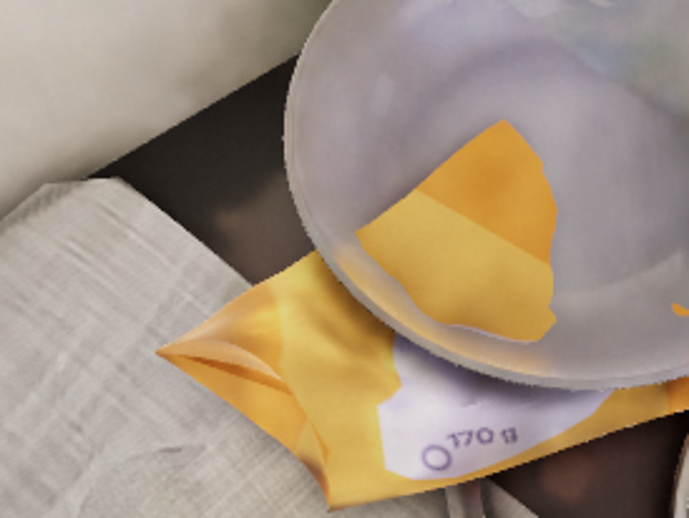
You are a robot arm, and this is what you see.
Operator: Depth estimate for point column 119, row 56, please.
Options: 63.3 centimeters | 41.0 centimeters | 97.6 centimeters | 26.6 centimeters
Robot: 26.6 centimeters
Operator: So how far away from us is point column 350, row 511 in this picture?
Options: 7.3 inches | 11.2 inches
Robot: 7.3 inches
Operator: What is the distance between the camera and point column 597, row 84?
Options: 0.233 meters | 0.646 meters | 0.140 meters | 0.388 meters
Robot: 0.233 meters
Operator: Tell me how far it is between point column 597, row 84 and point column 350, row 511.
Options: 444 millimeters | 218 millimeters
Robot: 218 millimeters
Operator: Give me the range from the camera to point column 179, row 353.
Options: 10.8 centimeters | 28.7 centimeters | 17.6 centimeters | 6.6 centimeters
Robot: 17.6 centimeters
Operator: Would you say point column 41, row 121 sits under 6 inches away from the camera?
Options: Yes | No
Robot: No
